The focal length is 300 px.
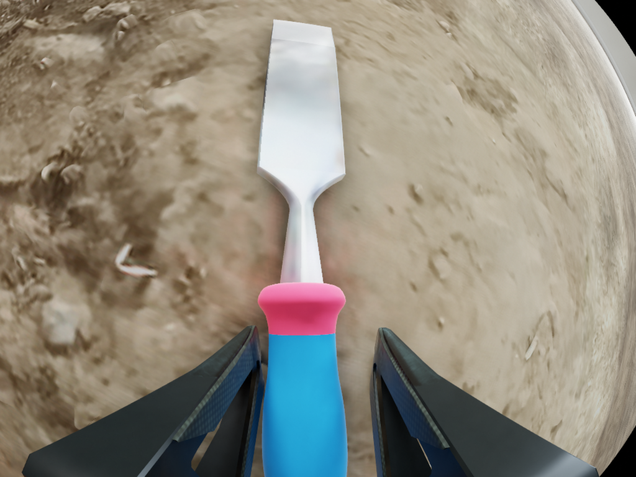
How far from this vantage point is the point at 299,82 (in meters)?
0.12

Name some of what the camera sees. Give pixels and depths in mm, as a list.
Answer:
- chisel (297, 94): 121 mm

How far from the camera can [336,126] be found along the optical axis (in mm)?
120

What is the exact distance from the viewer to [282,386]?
84 millimetres

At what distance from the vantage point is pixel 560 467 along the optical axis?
2.5 centimetres

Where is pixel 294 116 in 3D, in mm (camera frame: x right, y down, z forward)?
(-10, -50, 117)

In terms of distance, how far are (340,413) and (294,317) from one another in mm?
36

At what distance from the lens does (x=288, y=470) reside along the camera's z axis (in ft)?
0.24

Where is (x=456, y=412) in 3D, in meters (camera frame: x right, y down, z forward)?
(0.026, 0.033, 0.047)

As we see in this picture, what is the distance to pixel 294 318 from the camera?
0.09 m

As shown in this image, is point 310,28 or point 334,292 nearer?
point 334,292

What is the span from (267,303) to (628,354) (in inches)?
34.55

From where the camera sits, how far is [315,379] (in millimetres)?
84

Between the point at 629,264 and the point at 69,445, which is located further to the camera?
the point at 629,264

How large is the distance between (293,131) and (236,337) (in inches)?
3.14

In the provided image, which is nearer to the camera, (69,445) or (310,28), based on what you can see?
(69,445)

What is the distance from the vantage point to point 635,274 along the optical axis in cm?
47.3
